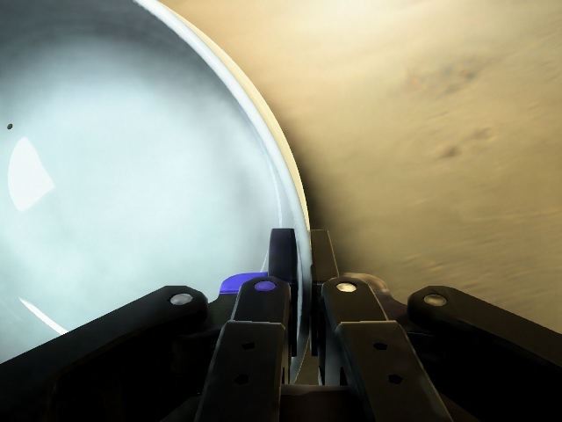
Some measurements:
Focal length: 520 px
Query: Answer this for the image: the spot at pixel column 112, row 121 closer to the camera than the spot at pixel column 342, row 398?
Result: No
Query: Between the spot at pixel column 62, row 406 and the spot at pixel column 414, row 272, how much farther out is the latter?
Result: Around 0.122 m
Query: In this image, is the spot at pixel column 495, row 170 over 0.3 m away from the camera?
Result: No
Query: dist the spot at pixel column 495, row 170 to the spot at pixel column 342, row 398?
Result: Around 0.136 m
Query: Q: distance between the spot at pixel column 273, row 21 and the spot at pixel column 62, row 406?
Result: Around 0.151 m
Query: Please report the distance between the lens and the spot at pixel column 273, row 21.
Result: Around 0.192 m
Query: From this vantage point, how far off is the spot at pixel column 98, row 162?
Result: Around 0.201 m
